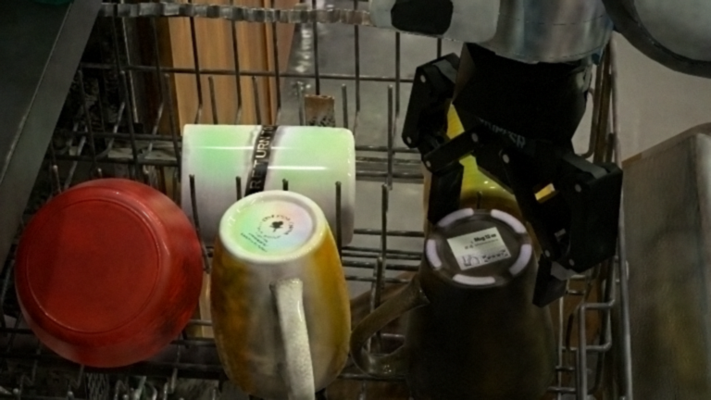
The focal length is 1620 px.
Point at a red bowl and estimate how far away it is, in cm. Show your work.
Position in the image: (105, 302)
Opposite edges: (40, 340), (176, 204)
Apparent size = sqrt((176 - 40)^2 + (340 - 204)^2) = 192 px
True size: about 11.8 cm
Depth = focal length * true size / apparent size = 1620 * 11.8 / 192 = 99.6 cm
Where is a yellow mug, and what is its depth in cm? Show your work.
Position in the image: (255, 273)
Opposite edges: (210, 294), (347, 294)
Apparent size = 347 - 210 = 137 px
True size: about 8.4 cm
Depth = focal length * true size / apparent size = 1620 * 8.4 / 137 = 99.3 cm
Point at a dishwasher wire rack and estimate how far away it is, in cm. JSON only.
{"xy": [99, 149], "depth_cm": 129.7}
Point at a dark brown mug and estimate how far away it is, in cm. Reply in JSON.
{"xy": [470, 267], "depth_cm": 94.8}
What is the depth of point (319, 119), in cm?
125.2
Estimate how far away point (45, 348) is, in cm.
108.3
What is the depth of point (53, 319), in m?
0.97
